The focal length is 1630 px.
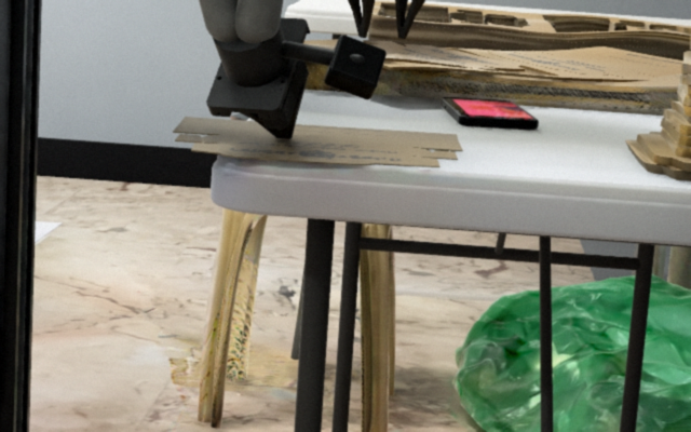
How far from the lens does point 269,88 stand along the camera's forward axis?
1.360 m

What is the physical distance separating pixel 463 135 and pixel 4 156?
54.6cm

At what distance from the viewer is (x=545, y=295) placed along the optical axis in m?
1.660

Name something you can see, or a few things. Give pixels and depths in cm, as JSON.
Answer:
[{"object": "cream plastic stool", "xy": [232, 288], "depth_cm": 296.2}, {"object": "single brown box blank", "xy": [369, 139], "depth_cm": 148.8}, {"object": "brown cardboard sheet", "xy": [600, 64], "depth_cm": 205.1}]

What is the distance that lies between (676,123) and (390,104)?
41.9 cm

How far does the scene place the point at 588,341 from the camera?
3.083 meters

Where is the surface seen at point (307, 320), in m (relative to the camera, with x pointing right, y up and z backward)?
(-0.035, -0.095, -1.480)

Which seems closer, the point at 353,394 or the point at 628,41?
the point at 628,41

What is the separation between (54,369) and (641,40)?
1.555 m

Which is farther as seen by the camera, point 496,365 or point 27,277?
point 496,365

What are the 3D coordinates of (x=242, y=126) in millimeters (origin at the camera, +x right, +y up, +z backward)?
(-96, 83, -1517)

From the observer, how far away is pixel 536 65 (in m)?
1.962

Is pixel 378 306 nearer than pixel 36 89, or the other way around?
pixel 36 89

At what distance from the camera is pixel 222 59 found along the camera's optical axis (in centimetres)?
135.3

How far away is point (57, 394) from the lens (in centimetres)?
313.6

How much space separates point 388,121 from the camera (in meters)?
1.639

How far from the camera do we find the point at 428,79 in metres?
1.857

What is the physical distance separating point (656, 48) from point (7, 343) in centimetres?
97.3
